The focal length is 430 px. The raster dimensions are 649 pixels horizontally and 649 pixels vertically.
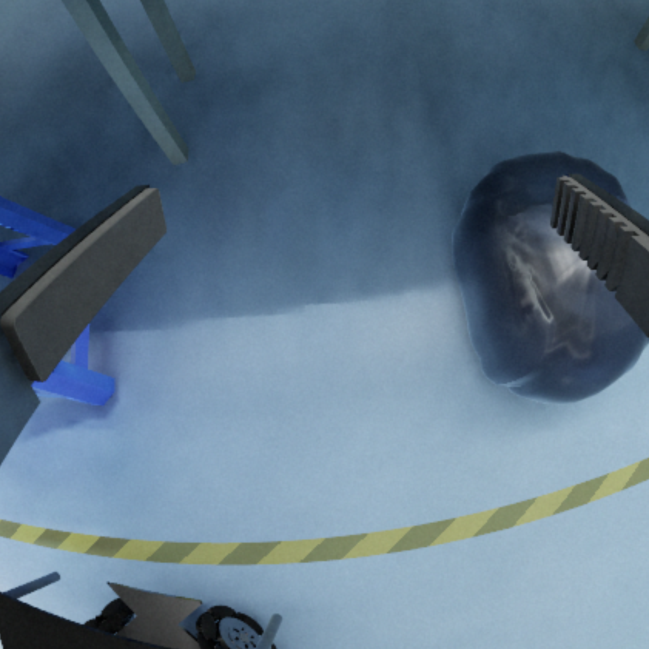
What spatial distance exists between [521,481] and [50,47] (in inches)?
77.67

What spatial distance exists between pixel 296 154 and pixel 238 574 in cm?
92.2

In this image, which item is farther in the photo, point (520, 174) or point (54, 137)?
point (54, 137)

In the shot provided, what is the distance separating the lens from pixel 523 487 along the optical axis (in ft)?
2.49

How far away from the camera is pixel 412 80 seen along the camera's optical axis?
95.2 centimetres

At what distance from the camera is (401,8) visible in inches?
39.76

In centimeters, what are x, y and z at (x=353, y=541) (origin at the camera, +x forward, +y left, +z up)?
(77.5, -4.8, -42.6)

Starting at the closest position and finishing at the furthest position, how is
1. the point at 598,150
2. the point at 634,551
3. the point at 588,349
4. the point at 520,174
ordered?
the point at 588,349
the point at 520,174
the point at 634,551
the point at 598,150

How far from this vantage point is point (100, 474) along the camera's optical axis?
2.778ft

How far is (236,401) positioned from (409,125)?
0.73 metres

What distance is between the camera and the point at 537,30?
3.141 feet

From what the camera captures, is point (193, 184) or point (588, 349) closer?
point (588, 349)

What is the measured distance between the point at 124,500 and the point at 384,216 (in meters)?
0.84

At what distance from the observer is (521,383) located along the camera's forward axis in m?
0.68

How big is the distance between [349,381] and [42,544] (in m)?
0.87

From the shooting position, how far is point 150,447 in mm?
848

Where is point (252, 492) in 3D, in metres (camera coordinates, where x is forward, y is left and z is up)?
(0.813, 0.147, -0.335)

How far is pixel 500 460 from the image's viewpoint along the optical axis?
775 millimetres

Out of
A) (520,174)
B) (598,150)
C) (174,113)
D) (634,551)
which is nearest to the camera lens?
(520,174)

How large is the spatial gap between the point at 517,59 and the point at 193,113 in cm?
89.7

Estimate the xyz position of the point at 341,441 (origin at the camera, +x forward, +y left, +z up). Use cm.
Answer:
(81.5, -3.0, -22.6)

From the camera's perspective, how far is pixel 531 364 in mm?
601
